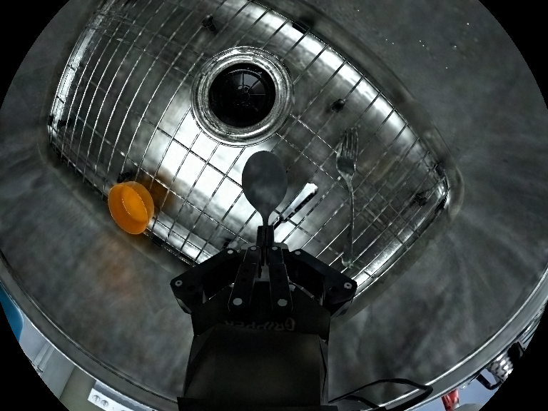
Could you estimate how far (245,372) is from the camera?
5.4 cm

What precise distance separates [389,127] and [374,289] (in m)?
0.261

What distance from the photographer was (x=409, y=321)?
0.206 meters

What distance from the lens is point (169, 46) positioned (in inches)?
7.13

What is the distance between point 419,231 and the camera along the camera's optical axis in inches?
10.55

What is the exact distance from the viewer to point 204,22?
150 millimetres

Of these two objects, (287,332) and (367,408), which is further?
(367,408)

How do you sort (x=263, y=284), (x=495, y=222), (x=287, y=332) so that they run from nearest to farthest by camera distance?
1. (x=287, y=332)
2. (x=263, y=284)
3. (x=495, y=222)

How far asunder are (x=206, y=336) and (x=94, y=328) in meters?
0.203

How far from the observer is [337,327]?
1.020ft

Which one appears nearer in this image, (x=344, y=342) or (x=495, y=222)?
(x=495, y=222)

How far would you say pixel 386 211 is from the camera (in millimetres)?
267

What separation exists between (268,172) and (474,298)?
0.976ft

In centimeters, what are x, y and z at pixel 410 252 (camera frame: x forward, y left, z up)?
(27.2, -22.7, -7.8)

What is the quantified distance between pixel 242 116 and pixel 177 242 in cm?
21.2

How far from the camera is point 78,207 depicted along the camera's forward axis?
0.209 m

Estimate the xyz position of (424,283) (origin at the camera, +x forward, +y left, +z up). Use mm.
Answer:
(222, -224, -116)
